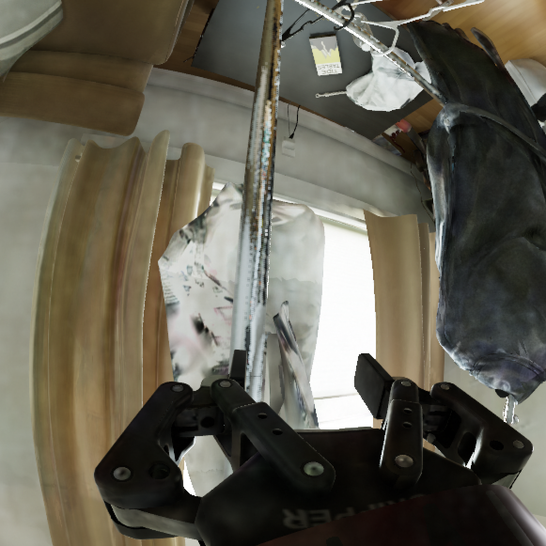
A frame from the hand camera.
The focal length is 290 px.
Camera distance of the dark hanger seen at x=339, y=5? 418 mm
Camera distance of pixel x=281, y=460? 65 mm
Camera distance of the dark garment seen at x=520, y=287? 505 mm
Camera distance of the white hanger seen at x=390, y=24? 445 mm
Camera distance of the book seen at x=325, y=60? 857 mm
